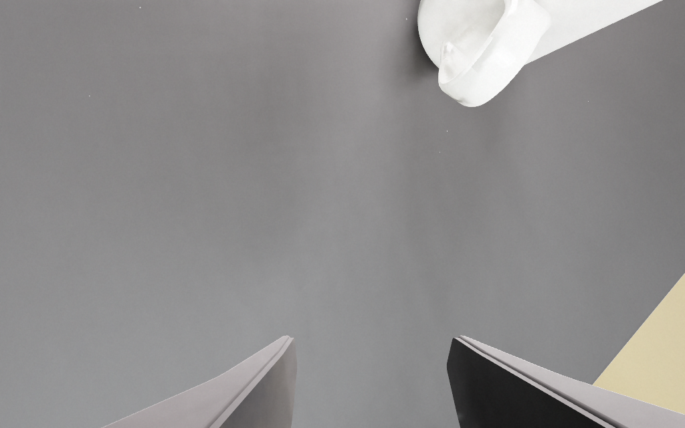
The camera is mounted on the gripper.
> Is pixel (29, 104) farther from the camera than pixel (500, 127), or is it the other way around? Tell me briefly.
Looks like pixel (500, 127).
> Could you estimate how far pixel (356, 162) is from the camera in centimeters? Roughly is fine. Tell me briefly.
About 25cm.
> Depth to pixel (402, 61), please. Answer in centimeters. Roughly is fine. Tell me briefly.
Maybe 25cm.
